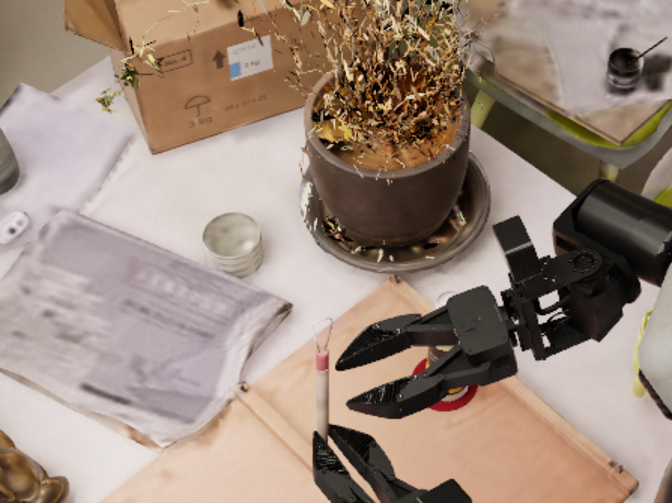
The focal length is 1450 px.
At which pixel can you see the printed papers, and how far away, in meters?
[92, 280], 2.062 meters

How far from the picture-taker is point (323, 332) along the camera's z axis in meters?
2.007

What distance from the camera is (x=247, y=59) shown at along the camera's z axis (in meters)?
2.141

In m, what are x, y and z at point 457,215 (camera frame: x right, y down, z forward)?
(0.178, -0.053, 2.116)

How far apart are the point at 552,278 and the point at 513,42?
1373 mm

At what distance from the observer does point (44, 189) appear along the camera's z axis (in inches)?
85.68

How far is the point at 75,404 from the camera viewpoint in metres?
1.945

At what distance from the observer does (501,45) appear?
2674mm

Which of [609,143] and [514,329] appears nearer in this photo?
[514,329]

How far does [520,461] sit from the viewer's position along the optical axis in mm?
1876

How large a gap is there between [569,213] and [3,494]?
31.88 inches

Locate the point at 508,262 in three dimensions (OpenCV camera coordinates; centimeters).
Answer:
(15.9, 1.0, 132.4)

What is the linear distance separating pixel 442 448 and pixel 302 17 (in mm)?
586

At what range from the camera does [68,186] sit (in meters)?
2.177

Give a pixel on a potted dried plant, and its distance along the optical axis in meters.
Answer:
[403, 173], 1.914 meters

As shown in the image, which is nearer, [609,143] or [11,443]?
[11,443]

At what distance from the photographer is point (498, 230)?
134.1 centimetres

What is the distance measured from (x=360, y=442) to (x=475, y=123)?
4.968ft

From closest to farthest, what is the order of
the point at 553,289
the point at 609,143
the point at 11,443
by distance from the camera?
the point at 553,289 → the point at 11,443 → the point at 609,143
